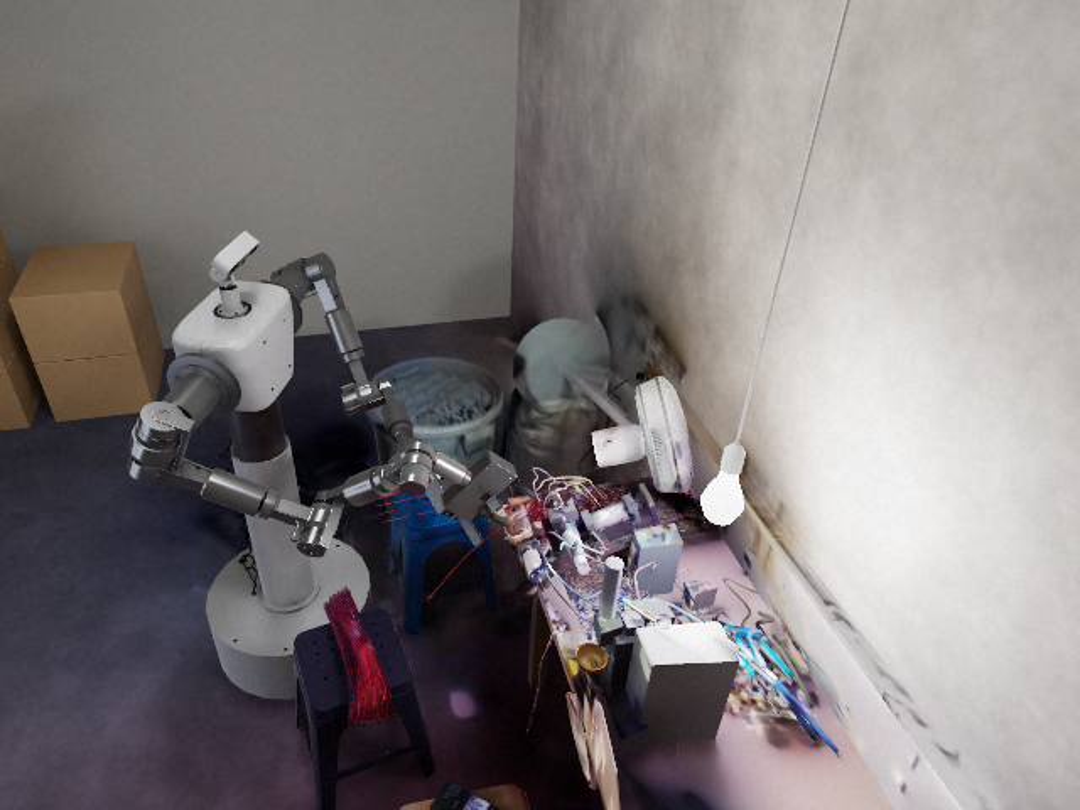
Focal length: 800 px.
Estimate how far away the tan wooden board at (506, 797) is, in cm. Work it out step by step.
Real size ≈ 10.2 cm
Edge pixels: (479, 797), (522, 797)
Size in pixels = 522 − 479 = 43 px
Depth = focal length × real size ÷ size in pixels = 800 × 10.2 ÷ 43 = 189.8 cm
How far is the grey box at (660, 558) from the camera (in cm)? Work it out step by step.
Real size ≈ 12.4 cm
Edge pixels: (629, 553), (678, 561)
Size in pixels = √((678 − 629)² + (561 − 553)²) = 50 px
Depth = focal length × real size ÷ size in pixels = 800 × 12.4 ÷ 50 = 198.4 cm
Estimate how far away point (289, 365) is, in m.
2.114
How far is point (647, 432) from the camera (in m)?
2.091
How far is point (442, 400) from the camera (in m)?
3.099
